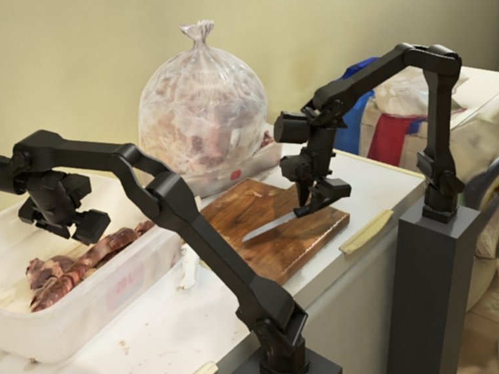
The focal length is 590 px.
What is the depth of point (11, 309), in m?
1.188
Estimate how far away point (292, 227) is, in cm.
133.7
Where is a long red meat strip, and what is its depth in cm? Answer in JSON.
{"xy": [68, 283], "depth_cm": 115.6}
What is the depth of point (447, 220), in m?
1.361
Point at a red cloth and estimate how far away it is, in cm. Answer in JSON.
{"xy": [396, 130], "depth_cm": 182.8}
